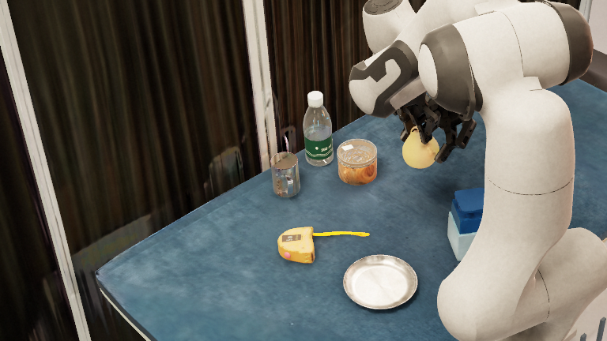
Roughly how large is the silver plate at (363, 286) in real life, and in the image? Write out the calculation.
Real size ~ 13.7 cm
Opposite edges: (343, 282), (417, 282)
Size in pixels = 417 - 343 = 74 px
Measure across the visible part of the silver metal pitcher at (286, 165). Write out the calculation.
Real size ~ 5.5 cm
Opposite edges: (271, 167), (297, 165)
Size in pixels = sqrt((297 - 271)**2 + (167 - 165)**2) = 26 px
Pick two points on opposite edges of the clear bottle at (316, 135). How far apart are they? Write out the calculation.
Real size ~ 5.8 cm
Opposite edges: (304, 136), (331, 135)
Size in pixels = sqrt((331 - 304)**2 + (136 - 135)**2) = 27 px
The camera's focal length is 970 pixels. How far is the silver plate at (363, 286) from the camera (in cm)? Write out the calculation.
Distance from the camera = focal length * real size / size in pixels = 970 * 13.7 / 74 = 179.6 cm
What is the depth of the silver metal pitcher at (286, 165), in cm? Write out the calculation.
Distance from the camera = focal length * real size / size in pixels = 970 * 5.5 / 26 = 205.2 cm
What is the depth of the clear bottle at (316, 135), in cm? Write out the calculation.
Distance from the camera = focal length * real size / size in pixels = 970 * 5.8 / 27 = 208.4 cm
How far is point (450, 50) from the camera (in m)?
1.16
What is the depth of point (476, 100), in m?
1.17
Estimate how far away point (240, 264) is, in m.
1.87
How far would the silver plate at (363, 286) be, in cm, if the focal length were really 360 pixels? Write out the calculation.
Distance from the camera = focal length * real size / size in pixels = 360 * 13.7 / 74 = 66.6 cm
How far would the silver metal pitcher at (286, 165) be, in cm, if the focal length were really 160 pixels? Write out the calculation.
Distance from the camera = focal length * real size / size in pixels = 160 * 5.5 / 26 = 33.8 cm
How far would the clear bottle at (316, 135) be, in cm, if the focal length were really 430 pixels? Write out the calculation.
Distance from the camera = focal length * real size / size in pixels = 430 * 5.8 / 27 = 92.4 cm
